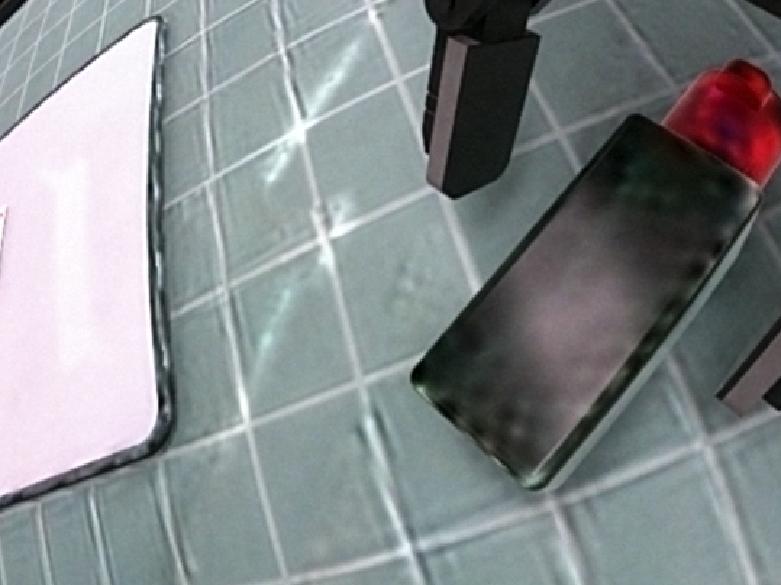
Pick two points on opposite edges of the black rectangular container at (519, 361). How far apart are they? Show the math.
True size ≈ 3.7 cm
Opposite edges: (552, 202), (691, 319)
Apparent size = √((691 − 552)² + (319 − 202)²) = 182 px
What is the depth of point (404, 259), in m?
0.159
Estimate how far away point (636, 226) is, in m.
0.106
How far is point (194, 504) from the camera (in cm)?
15.7
